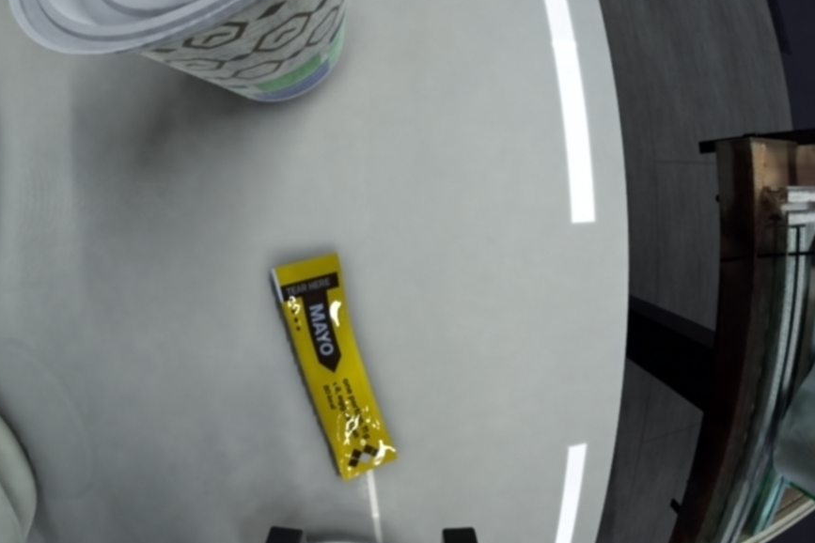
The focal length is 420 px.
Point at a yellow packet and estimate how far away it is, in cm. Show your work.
Location: (357, 412)
Edge pixels: (304, 376), (360, 359)
Size in the image = sqrt((360 - 304)^2 + (376 - 359)^2) = 59 px
Actual size ≈ 2.7 cm
Depth = focal length * actual size / size in the image = 420 * 2.7 / 59 = 19.2 cm
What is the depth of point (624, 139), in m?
1.028
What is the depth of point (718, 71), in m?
1.007
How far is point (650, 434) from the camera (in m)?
1.165
